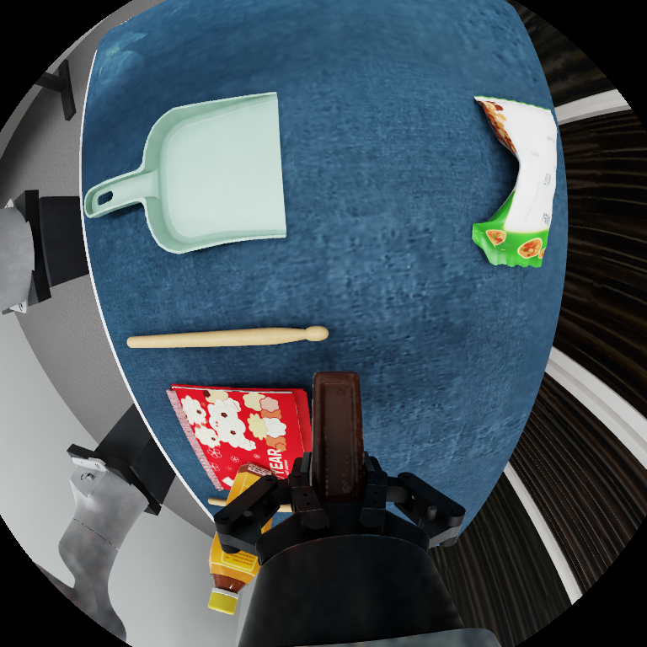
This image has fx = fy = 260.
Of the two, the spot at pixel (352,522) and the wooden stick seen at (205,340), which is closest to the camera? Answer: spot at pixel (352,522)
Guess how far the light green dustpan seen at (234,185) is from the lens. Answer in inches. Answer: 7.9
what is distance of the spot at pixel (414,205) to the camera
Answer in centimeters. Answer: 21.1
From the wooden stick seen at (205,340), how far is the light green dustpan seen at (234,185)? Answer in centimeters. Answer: 15.1
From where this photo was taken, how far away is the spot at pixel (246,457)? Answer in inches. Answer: 12.1
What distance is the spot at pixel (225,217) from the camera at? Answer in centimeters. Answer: 21.1
